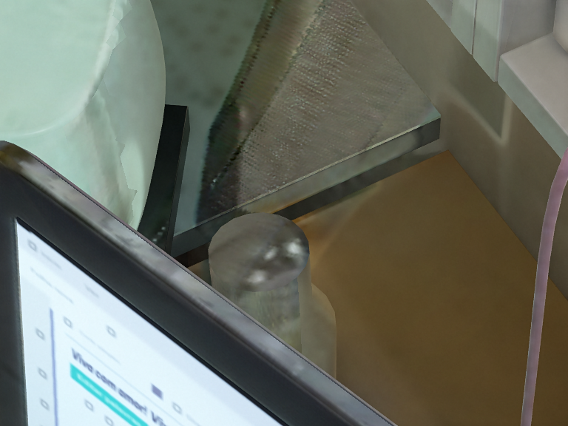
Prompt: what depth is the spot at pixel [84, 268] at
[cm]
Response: 56.9 cm.

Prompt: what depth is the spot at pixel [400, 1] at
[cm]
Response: 102.7 cm.

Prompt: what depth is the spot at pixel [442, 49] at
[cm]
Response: 100.2 cm.

